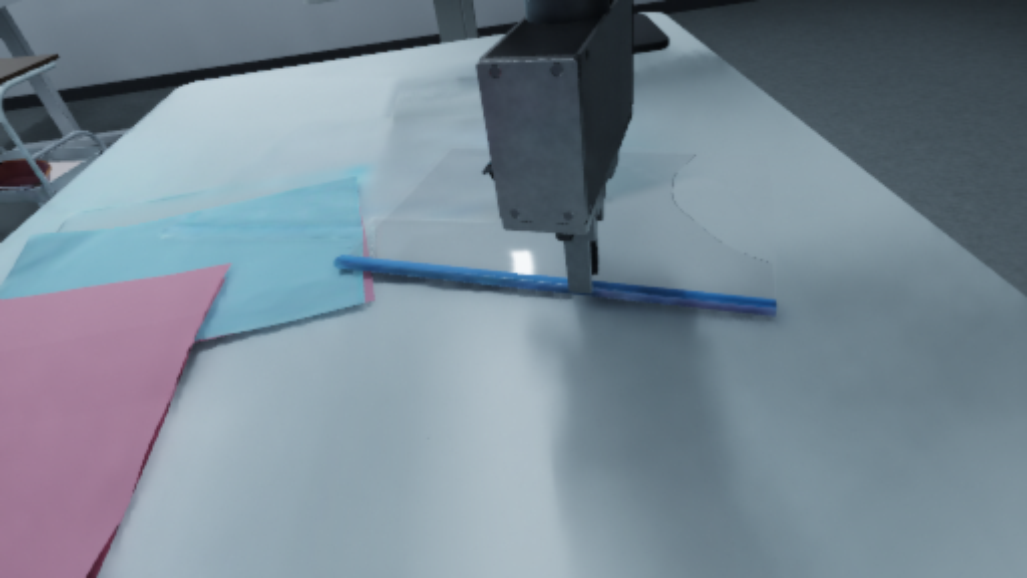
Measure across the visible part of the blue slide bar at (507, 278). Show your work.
Physical size ≈ 31.4 cm
Opposite edges: (335, 259), (775, 308)
Size in pixels = √((775 - 335)² + (308 - 259)²) = 443 px
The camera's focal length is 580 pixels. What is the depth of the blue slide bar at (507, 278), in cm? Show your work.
Depth = focal length · physical size / size in pixels = 580 · 31.4 / 443 = 41.1 cm
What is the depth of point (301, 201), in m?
0.553
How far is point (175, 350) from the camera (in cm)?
38.9
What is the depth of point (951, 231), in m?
1.606
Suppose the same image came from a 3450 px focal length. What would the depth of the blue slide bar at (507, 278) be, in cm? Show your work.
Depth = focal length · physical size / size in pixels = 3450 · 31.4 / 443 = 244.5 cm
